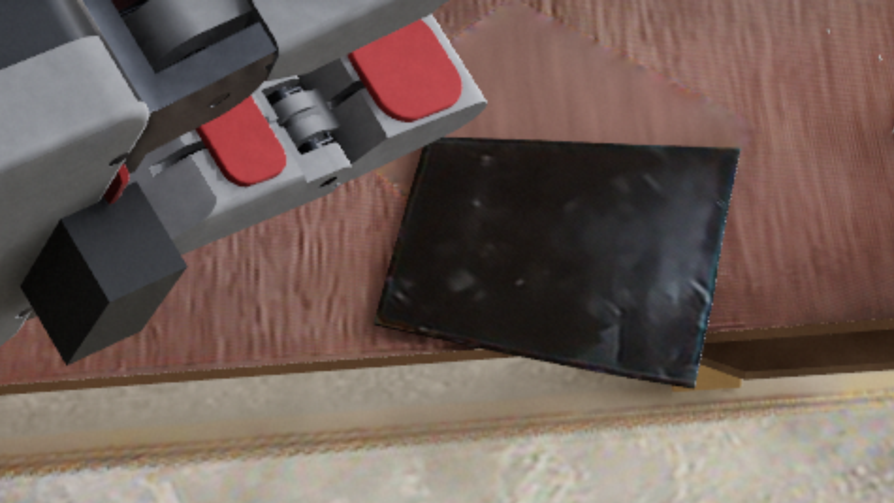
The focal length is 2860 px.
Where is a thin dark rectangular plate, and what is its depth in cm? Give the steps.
Pixel: (499, 275)
Endpoints: (404, 212), (717, 269)
Apparent size = sqrt((717 - 404)**2 + (269 - 212)**2) = 318 px
Real size ~ 9.9 cm
Distance = focal length * real size / apparent size = 2860 * 9.9 / 318 = 89.0 cm
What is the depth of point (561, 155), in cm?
90.7
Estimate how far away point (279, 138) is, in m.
0.767
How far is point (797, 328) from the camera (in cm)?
85.7
